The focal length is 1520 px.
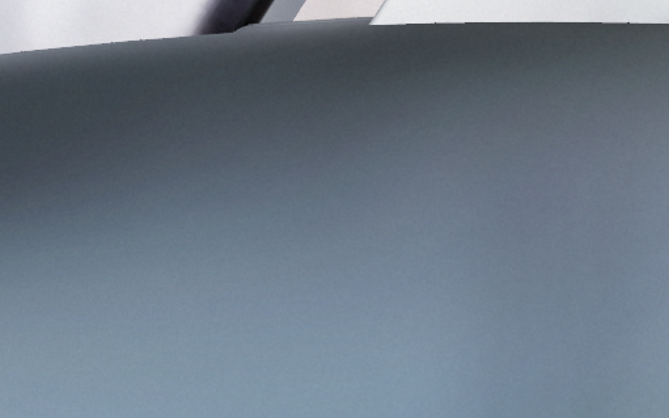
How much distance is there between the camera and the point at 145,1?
0.22 meters

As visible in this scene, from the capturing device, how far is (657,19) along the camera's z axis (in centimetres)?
20.8

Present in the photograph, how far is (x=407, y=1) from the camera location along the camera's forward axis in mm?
214

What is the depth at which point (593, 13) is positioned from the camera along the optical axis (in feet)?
0.69

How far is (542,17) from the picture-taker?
0.21 m

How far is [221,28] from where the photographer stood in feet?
0.71

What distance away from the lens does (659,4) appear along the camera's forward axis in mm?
208

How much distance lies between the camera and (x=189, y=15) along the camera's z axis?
219mm

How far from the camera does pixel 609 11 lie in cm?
21.0
